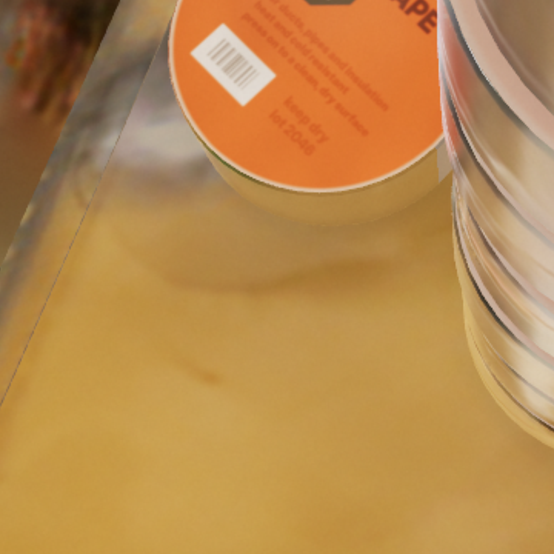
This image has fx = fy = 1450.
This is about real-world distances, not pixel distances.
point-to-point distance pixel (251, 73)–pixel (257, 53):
0.9 centimeters
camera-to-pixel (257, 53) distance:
58.1 centimeters
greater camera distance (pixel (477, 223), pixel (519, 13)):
pixel (477, 223)
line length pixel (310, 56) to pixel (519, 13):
32.7 centimeters
